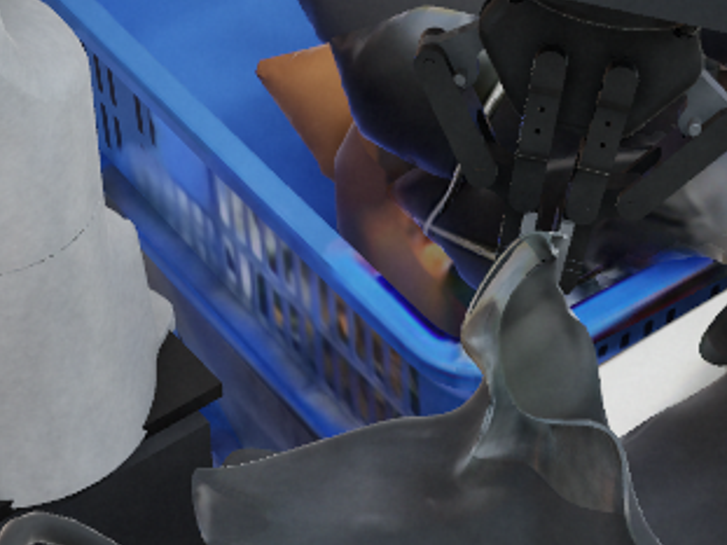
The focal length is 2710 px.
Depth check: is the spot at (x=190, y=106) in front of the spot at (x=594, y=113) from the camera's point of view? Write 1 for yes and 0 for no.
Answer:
0
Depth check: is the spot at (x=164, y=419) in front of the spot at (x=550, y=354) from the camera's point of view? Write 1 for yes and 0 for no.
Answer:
0
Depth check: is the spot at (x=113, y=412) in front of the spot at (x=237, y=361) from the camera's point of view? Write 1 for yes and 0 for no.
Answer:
1
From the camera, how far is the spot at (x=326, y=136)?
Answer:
Roughly 154 centimeters
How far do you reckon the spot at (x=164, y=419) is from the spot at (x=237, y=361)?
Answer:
Roughly 28 centimeters
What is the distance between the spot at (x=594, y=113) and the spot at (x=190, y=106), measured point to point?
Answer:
Roughly 50 centimeters
